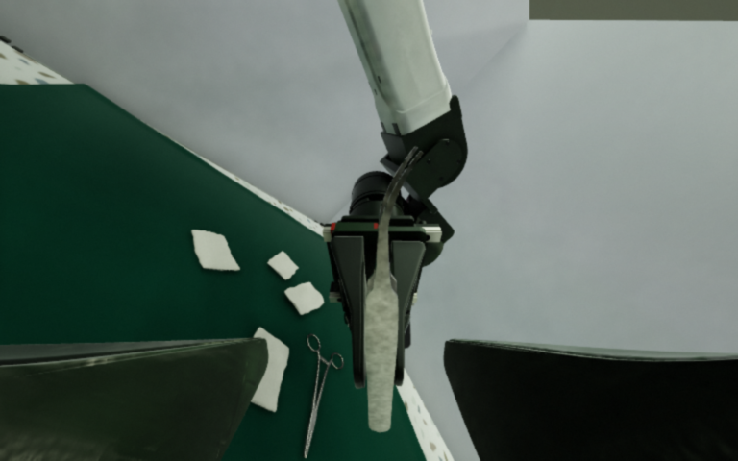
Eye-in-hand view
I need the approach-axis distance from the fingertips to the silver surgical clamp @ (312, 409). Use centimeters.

Still 10.9 cm.

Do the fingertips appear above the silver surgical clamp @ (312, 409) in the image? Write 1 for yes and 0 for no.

1.

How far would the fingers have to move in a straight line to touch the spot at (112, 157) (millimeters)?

It's 423 mm.

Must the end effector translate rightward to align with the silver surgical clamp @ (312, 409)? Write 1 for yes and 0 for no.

0

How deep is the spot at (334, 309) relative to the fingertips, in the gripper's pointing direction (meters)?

About 0.303 m, forward only.

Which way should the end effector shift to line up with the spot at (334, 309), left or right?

Left!

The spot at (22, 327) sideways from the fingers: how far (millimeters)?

Maybe 221 mm left.

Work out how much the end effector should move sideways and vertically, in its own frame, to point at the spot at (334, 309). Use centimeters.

Go 6.3 cm left and 21.9 cm down.

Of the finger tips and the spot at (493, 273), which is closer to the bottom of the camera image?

The finger tips are closer to the bottom edge than the spot at (493, 273).

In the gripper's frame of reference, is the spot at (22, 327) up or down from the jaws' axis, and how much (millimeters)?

Move 42 mm down.

